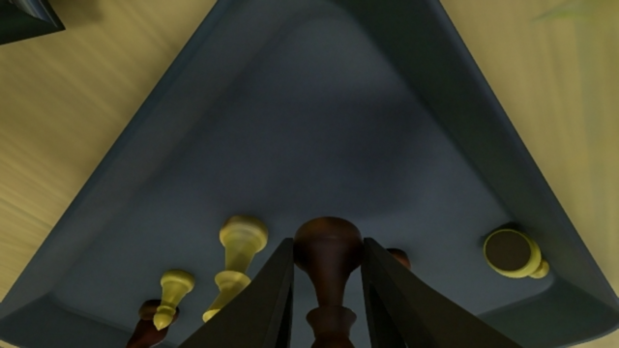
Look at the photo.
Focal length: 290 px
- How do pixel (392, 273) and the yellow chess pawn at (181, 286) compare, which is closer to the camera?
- pixel (392, 273)
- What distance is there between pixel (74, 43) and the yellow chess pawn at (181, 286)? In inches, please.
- 5.7 inches
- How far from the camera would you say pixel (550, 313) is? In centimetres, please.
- 20.1 centimetres
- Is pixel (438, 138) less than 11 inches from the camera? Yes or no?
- yes
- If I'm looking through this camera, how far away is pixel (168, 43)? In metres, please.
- 0.107 metres
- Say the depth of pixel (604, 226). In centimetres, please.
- 16.5 centimetres
